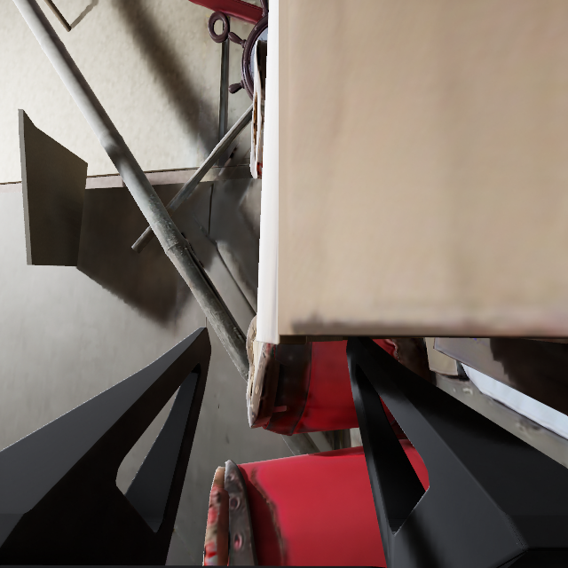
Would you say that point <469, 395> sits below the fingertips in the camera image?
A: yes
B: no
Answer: A
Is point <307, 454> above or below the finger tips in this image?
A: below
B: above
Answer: A
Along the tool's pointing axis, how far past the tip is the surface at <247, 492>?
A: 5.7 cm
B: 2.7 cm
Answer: B
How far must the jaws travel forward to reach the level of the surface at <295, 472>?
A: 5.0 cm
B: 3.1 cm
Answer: A
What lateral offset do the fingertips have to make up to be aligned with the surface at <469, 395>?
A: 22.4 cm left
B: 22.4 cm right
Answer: B
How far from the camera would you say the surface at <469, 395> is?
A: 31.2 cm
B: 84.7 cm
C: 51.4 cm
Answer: A
